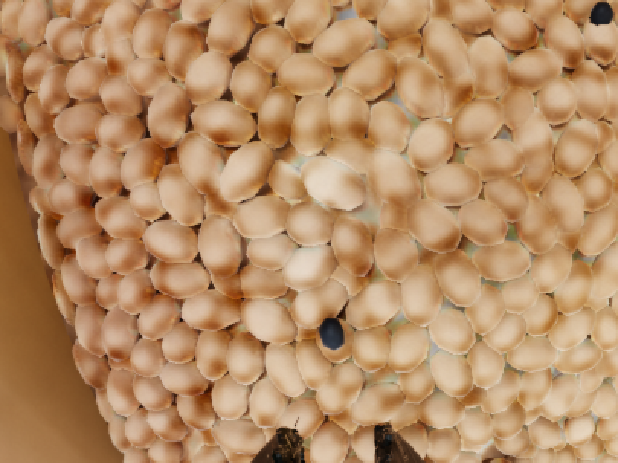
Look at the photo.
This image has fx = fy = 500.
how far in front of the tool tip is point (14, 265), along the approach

0.04 m

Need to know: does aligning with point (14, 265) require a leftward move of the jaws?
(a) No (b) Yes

b

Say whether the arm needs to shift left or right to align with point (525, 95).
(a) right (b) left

a

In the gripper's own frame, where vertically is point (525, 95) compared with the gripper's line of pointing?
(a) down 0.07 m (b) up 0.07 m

b

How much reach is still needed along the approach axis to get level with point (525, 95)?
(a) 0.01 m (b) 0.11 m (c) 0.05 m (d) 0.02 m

c

